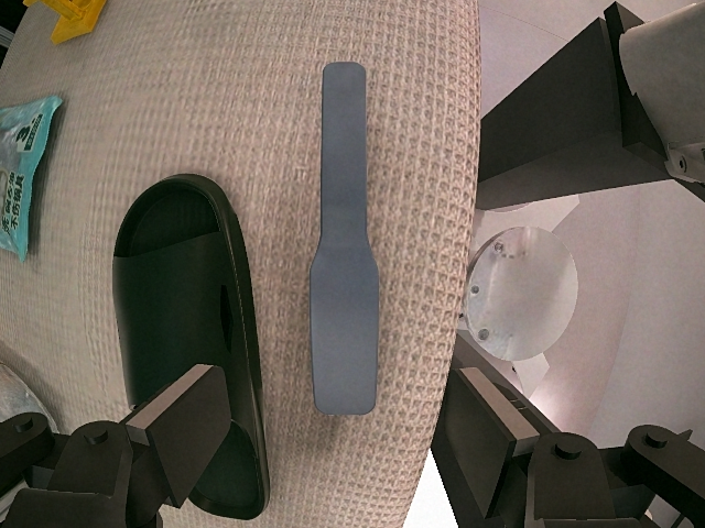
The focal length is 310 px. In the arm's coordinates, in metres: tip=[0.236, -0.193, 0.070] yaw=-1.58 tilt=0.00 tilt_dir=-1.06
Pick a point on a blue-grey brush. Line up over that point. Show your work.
Blue-grey brush: at (335, 369)
Spot straight below the gripper: (343, 320)
Gap right in the picture ≈ -0.005 m
Gap up in the picture ≈ -0.028 m
Picture right, in the arm's axes = (cos(yaw), sin(yaw)) = (cos(-1.58), sin(-1.58)) = (-0.009, -1.000)
Picture up, in the arm's axes = (-sin(yaw), cos(yaw)) = (1.000, -0.009)
Move = gap right × picture right + gap up × picture up = -0.005 × (-0.009, -1.000) + (-0.028) × (1.000, -0.009) = (-0.028, 0.005) m
Target = tip + move = (0.236, -0.193) + (-0.028, 0.005) = (0.208, -0.188) m
Distance to move = √((-0.028)² + 0.005²) = 0.028 m
Lined up already (within 0.02 m)? 0.028 ≥ 0.02, so no
